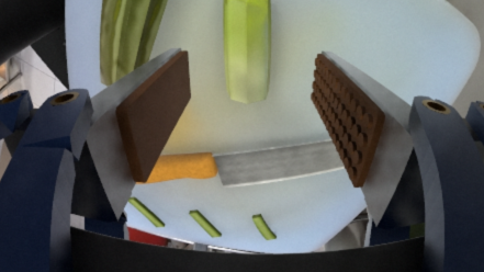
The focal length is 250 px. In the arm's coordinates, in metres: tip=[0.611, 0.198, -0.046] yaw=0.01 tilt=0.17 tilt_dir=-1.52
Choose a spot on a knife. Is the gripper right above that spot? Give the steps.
Knife: at (239, 172)
Spot straight below the gripper: (251, 41)
Gap right in the picture: about -0.007 m
Gap up in the picture: about -0.126 m
Picture right, in the arm's axes = (cos(yaw), sin(yaw)) = (cos(0.01), sin(0.01)) = (1.000, 0.010)
Picture up, in the arm's axes = (-sin(yaw), cos(yaw)) = (-0.010, 1.000)
Move = gap right * picture right + gap up * picture up = -0.007 * (1.000, 0.010) + (-0.126) * (-0.010, 1.000) = (-0.006, -0.126) m
New position = tip + move = (0.611, 0.198) + (-0.006, -0.126) = (0.605, 0.072) m
Distance to move = sqrt((-0.006)^2 + (-0.126)^2) = 0.126 m
Lined up (within 0.02 m)? 0.126 >= 0.02, so no
